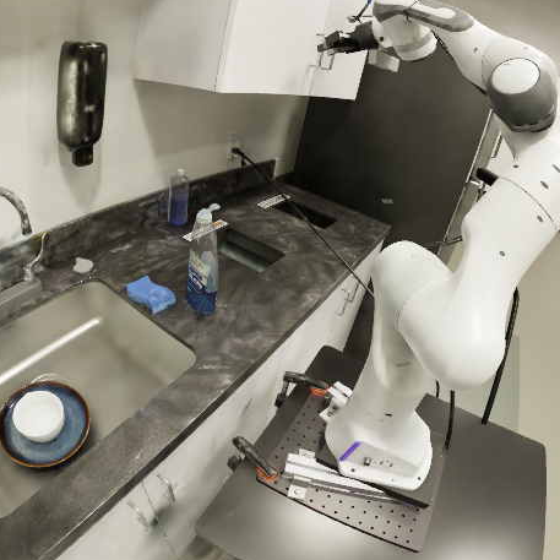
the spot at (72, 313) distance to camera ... 32.6 inches.
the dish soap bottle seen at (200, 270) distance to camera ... 29.5 inches.
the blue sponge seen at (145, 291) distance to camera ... 31.6 inches.
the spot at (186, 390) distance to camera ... 24.7 inches.
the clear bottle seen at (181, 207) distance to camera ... 43.1 inches.
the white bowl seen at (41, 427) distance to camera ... 23.7 inches.
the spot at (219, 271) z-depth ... 37.8 inches.
